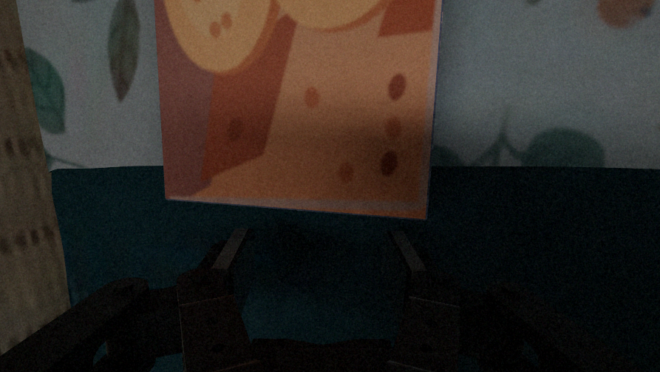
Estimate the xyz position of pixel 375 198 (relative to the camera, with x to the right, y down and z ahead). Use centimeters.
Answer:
(1.4, 0.4, 12.2)

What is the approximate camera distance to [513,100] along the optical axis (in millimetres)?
153

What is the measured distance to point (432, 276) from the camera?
0.110m

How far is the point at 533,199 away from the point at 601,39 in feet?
0.214

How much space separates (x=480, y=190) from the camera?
16.3 cm

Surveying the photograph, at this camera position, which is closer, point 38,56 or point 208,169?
point 208,169

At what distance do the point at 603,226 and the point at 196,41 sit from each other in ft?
0.559

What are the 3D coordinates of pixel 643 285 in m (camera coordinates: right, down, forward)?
(0.129, 0.041, 0.157)

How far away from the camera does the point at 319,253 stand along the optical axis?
0.183 m

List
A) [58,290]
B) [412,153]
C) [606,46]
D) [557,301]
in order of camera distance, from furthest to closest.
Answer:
[58,290] → [557,301] → [606,46] → [412,153]

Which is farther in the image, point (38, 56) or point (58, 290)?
point (58, 290)

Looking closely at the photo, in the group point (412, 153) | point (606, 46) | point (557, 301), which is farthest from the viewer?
point (557, 301)

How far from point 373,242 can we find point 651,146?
116mm

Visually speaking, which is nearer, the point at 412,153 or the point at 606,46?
the point at 412,153

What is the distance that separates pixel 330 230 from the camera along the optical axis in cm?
18.0

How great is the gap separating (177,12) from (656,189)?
188 mm

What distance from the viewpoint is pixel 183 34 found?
12.4 cm

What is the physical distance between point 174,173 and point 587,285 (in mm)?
172

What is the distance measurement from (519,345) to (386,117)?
74mm

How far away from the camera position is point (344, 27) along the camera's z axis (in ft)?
0.372

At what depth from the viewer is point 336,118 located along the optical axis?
4.69 inches

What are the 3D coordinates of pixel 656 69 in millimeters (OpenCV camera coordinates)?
(122, -43, 141)

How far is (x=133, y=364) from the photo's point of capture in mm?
102
